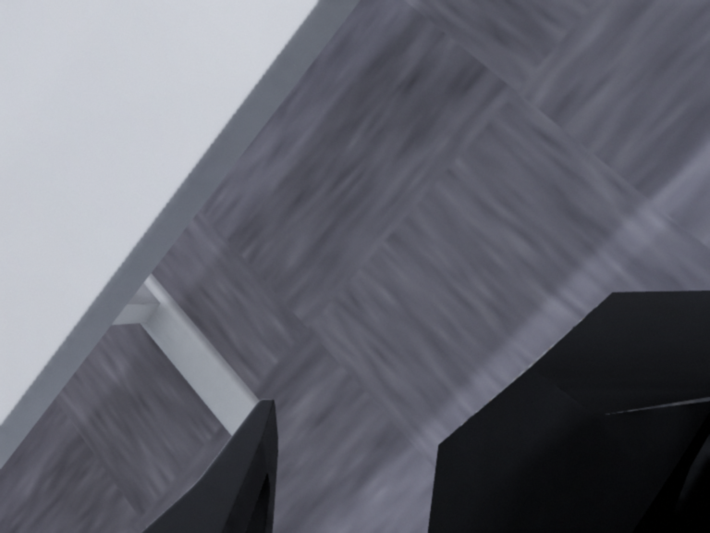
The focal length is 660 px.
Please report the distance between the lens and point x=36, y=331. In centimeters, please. 31.5 cm
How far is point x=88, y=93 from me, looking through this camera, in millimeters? 308 mm
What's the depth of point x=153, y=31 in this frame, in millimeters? 294 mm
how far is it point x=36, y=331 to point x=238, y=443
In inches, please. 9.4 in
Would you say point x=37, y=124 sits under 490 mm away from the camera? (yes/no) yes
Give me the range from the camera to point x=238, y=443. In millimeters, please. 115 mm
